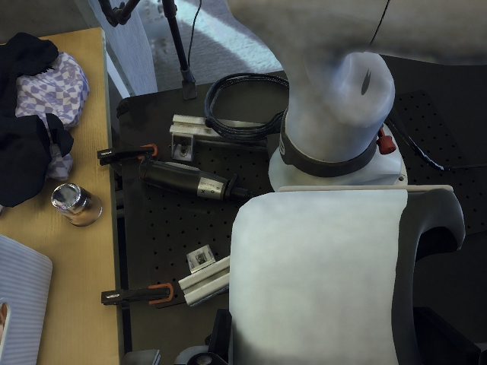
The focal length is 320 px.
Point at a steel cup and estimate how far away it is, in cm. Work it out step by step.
Pixel: (73, 195)
Endpoints: (53, 192), (98, 218)
Span in the image = sqrt((98 - 53)^2 + (218 - 192)^2) = 52 px
True span: about 8.7 cm
Depth = focal length * true span / span in the image = 320 * 8.7 / 52 = 53.5 cm
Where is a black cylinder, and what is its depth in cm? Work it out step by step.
Pixel: (170, 179)
Endpoints: (196, 196), (202, 171)
Span in the image = sqrt((202 - 196)^2 + (196 - 171)^2) = 26 px
True span: about 4.7 cm
Depth = focal length * true span / span in the image = 320 * 4.7 / 26 = 57.8 cm
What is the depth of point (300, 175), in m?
0.444
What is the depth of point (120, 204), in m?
1.078
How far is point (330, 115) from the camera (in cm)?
31.4
